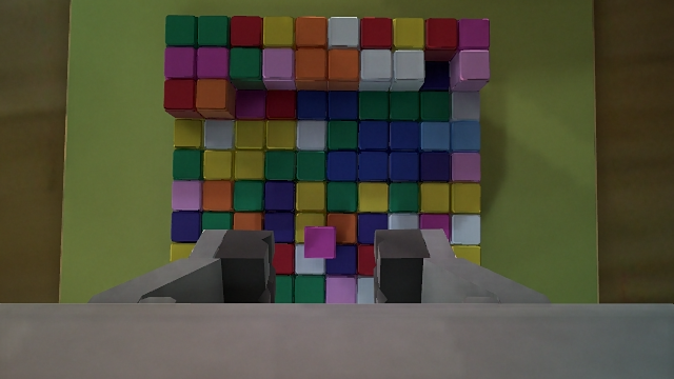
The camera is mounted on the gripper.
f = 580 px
[request] need the TCP aimed at the orange brick near (207, 96), camera frame up or down?
[reply] Up from the camera's view.
[request] To line the tool tip up with the red brick near (180, 104), do you move up or down in the image?
[reply] Nudge it up.
[request] teleop check: sideways distance from claw to the orange brick near (207, 96)?
[reply] 29 mm to the left to line up with the orange brick near (207, 96).
[request] If I'm looking through this camera, how far away is the orange brick near (207, 96)?
[reply] Approximately 141 mm.
[request] Tell me if the tool tip is pointed at the pink brick near (473, 68) with no more than 30 mm of miss. (yes/no)
[reply] no
